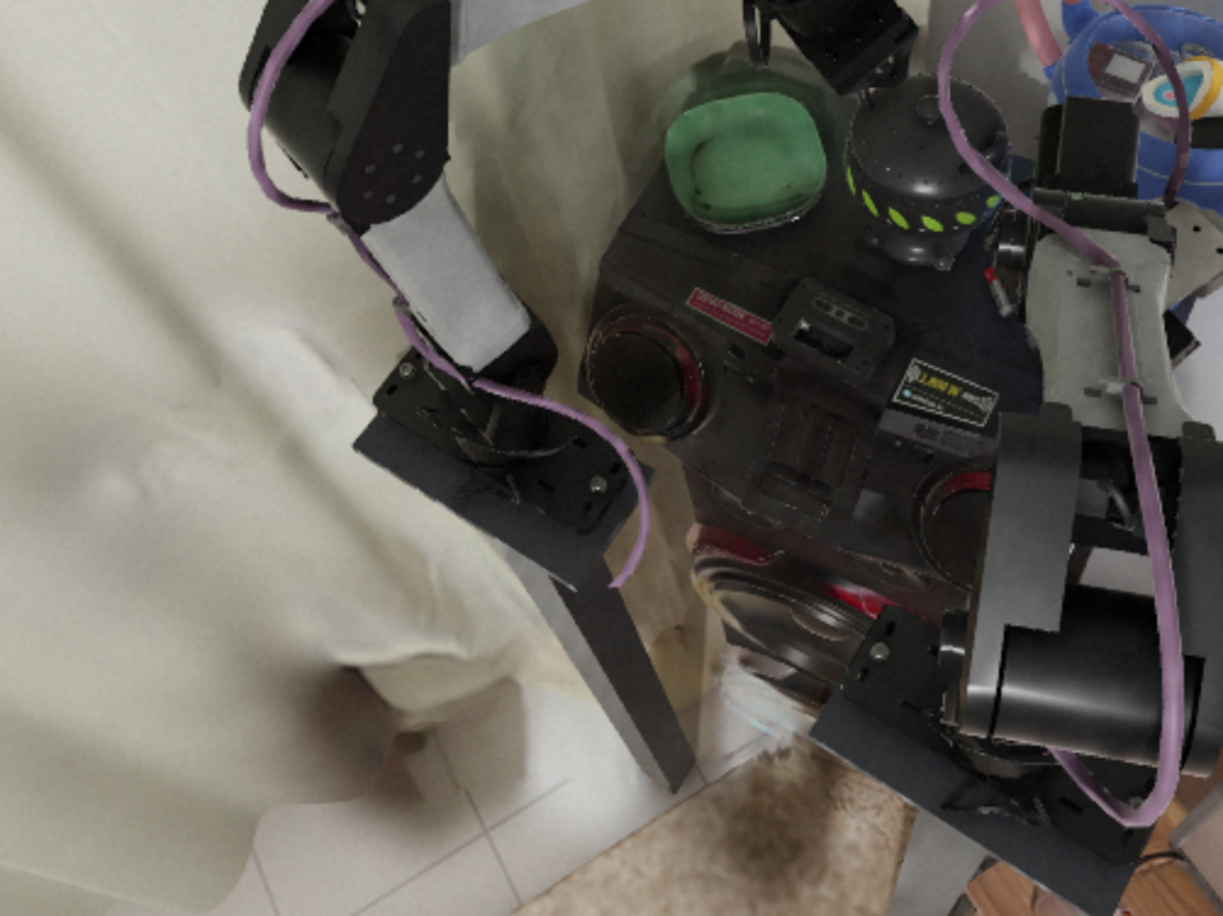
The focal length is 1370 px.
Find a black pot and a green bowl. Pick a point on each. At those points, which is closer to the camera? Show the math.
Black pot: pixel (941, 227), depth ≈ 105.0 cm
Green bowl: pixel (712, 181), depth ≈ 119.1 cm
Depths: 105.0 < 119.1
Answer: black pot
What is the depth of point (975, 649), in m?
0.498
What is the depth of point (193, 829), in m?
1.813
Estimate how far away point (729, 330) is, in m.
1.126
